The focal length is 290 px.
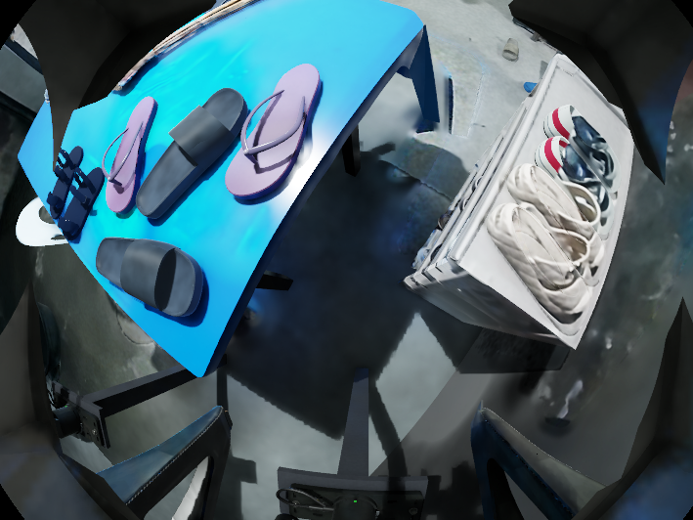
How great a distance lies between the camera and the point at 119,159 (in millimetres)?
414

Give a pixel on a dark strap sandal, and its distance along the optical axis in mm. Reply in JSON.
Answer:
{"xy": [55, 196], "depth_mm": 404}

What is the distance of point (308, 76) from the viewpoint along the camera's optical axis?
40.0 cm

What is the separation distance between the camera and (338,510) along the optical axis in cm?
28.4

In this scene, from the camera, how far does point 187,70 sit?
45.2cm

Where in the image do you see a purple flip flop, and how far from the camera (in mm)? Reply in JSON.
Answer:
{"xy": [289, 115], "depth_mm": 391}

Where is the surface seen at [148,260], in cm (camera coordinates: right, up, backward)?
(-28.6, 0.1, -34.4)

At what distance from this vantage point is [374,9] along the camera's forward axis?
440 millimetres

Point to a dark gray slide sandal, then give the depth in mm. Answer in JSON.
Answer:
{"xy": [126, 259], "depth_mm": 337}

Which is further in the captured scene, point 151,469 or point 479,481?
point 479,481

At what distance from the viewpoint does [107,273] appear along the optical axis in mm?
381

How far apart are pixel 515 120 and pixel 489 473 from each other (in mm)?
841

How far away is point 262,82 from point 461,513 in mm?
999

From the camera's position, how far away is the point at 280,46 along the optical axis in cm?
43.9

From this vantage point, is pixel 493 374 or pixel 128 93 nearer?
pixel 128 93

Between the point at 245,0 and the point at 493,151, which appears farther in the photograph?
the point at 493,151

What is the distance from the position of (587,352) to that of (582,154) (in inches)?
16.51

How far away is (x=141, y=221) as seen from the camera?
411 millimetres

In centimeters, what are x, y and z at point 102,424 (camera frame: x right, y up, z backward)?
(-50.2, -32.9, -36.1)

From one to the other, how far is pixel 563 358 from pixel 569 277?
0.30 m

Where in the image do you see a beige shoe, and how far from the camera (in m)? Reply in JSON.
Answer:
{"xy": [536, 258], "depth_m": 0.391}
